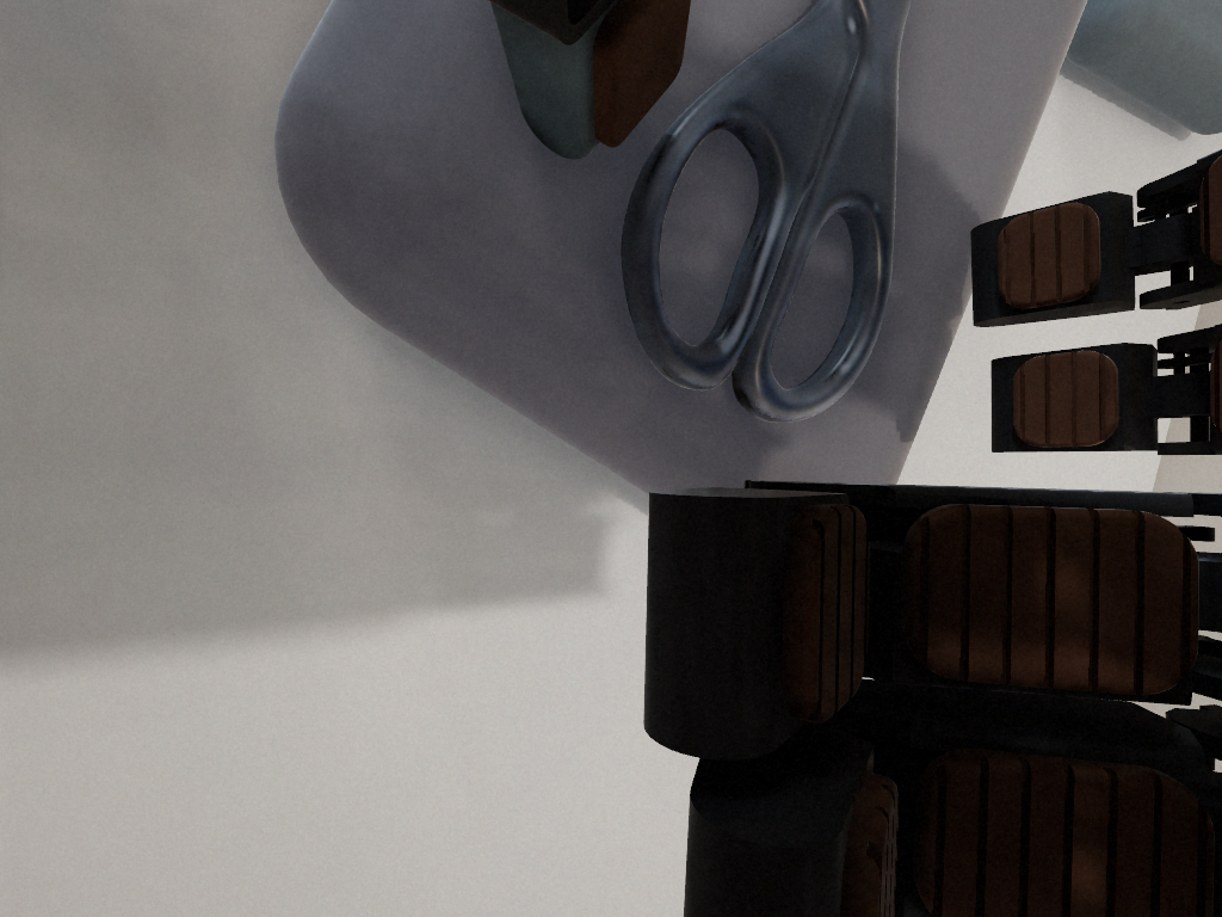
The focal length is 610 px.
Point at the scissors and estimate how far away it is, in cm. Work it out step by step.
Pixel: (813, 130)
Edge pixels: (745, 410), (772, 40)
Size in the image = sqrt((772 - 745)^2 + (410 - 40)^2) = 371 px
Physical size: about 6.3 cm
Distance = focal length * physical size / size in the image = 610 * 6.3 / 371 = 10.4 cm
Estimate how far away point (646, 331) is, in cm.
10.2
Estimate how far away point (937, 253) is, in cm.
13.8
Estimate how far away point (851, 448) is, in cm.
13.6
